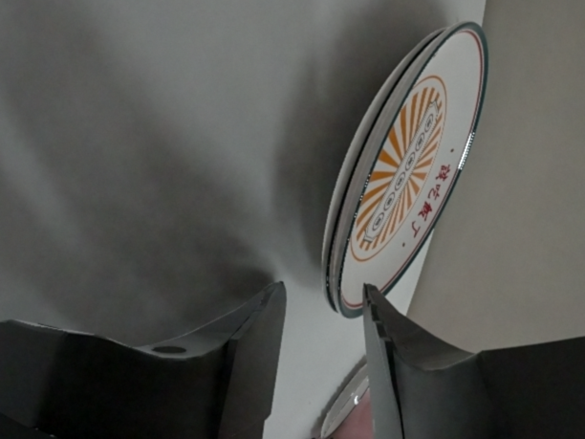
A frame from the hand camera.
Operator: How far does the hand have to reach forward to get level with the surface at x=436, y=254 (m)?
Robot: 0.242 meters more.
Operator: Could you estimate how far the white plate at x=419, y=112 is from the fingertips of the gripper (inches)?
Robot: Distance is 3.8 inches.
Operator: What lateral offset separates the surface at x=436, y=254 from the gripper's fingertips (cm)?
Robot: Roughly 16.3 centimeters to the right.
